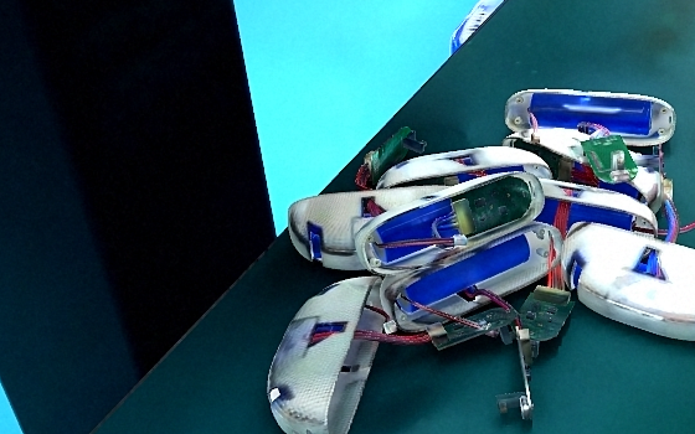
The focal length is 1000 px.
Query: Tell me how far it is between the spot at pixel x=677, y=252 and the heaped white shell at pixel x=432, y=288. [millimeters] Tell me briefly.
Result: Estimated: 116mm.
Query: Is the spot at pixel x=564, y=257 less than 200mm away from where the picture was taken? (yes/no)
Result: No.
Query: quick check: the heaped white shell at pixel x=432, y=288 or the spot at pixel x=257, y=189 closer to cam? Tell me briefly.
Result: The heaped white shell at pixel x=432, y=288 is closer to the camera.
